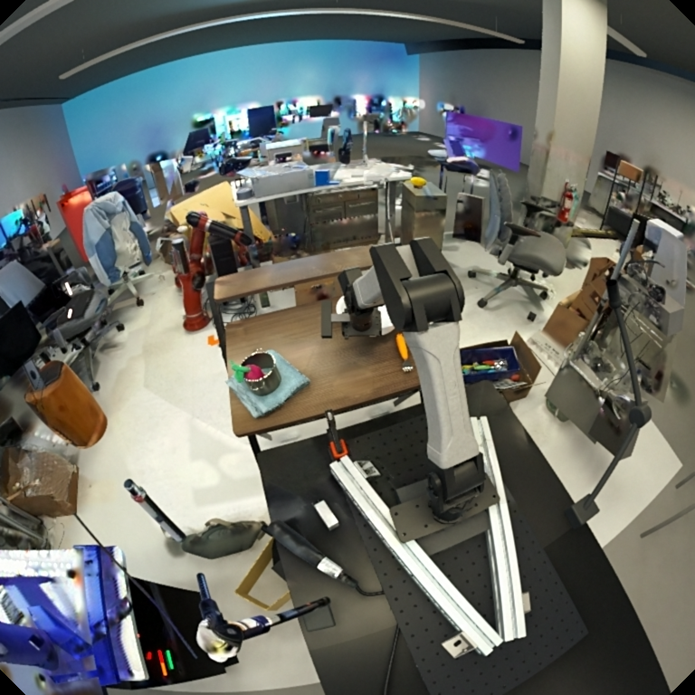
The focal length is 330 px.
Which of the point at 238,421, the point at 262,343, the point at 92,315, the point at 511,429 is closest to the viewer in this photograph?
the point at 511,429

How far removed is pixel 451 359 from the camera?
405 millimetres

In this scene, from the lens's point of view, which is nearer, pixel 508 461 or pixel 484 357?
pixel 508 461

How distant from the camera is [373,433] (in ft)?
2.253

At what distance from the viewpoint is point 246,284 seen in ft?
3.195

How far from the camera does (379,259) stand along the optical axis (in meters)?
0.414

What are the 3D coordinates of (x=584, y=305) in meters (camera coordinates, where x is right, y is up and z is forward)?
(1.574, 0.280, 1.765)

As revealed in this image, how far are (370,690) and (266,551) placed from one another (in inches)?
30.46

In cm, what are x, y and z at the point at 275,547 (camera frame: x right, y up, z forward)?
(-25.8, -72.0, 100.2)

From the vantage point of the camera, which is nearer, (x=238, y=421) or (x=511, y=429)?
(x=511, y=429)

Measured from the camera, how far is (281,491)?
0.607 m

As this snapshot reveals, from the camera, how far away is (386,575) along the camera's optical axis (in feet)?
1.538

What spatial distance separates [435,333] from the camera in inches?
15.66

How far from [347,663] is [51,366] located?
1.836 meters

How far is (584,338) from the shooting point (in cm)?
115.9

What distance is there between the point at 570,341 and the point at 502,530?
1716 mm

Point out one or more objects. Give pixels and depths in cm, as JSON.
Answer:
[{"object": "steel pot", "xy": [255, 388], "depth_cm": 77.4}, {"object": "light blue towel", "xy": [292, 385], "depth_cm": 81.0}]

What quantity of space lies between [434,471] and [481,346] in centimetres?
123.3
